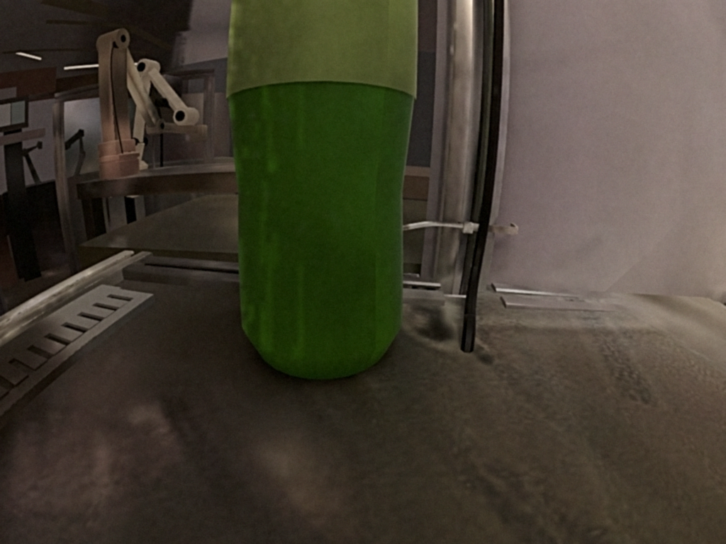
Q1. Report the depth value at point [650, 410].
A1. 0.082 metres

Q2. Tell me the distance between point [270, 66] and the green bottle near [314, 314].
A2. 0.067 metres

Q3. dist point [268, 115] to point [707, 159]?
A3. 0.268 metres

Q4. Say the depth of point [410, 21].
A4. 0.079 metres

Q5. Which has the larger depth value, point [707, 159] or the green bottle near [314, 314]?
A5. point [707, 159]

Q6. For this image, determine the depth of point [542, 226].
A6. 0.174 metres

